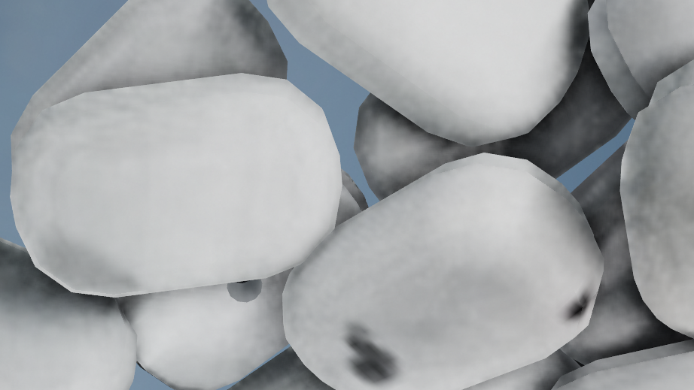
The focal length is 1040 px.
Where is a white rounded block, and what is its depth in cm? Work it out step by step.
Pixel: (259, 188)
Edges: (12, 206), (340, 165)
Size in the image = √((340 − 12)² + (206 − 165)²) = 331 px
Physical size ≈ 3.2 cm
Depth = focal length × physical size ÷ size in the image = 1040 × 3.2 ÷ 331 = 10.1 cm
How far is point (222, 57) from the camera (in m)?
0.11
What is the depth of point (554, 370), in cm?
10.9
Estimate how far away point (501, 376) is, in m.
0.11
